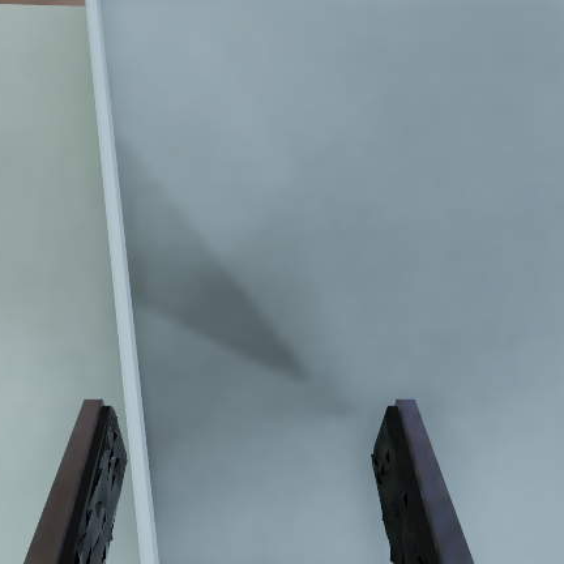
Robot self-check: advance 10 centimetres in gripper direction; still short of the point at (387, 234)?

No

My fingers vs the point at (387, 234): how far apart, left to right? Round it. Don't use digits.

Right: four centimetres

